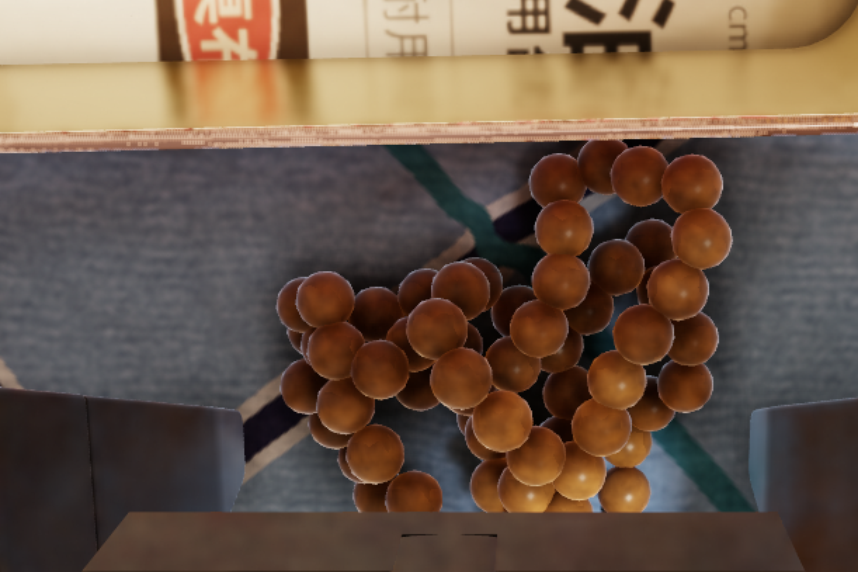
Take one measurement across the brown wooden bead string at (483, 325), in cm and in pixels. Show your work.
True size ≈ 6.1 cm
Edges: (285, 325), (714, 325)
Apparent size = 714 - 285 = 429 px
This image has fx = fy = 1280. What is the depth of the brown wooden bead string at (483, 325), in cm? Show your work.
Depth = focal length * true size / apparent size = 1280 * 6.1 / 429 = 18.2 cm
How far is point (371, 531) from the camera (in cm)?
9.1
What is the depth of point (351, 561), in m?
0.087
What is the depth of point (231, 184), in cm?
18.9
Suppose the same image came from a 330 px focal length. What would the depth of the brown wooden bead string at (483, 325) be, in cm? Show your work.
Depth = focal length * true size / apparent size = 330 * 6.1 / 429 = 4.7 cm
